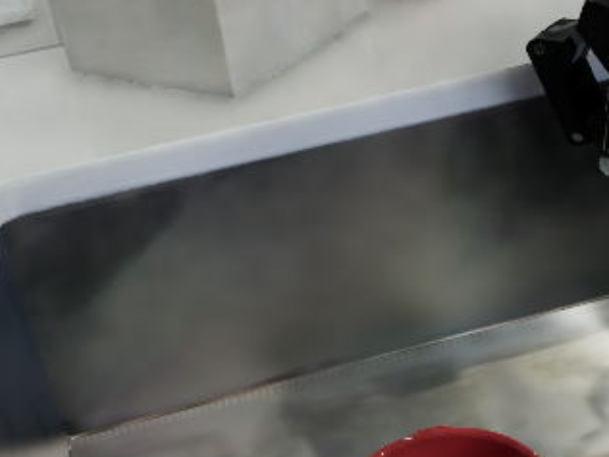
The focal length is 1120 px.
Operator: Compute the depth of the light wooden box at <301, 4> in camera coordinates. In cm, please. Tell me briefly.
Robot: About 64.5 cm.
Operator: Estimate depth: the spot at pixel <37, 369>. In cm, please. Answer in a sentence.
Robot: The camera is 59.9 cm from the spot at pixel <37, 369>.
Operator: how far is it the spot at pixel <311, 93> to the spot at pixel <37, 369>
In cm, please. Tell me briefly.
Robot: roughly 20.6 cm
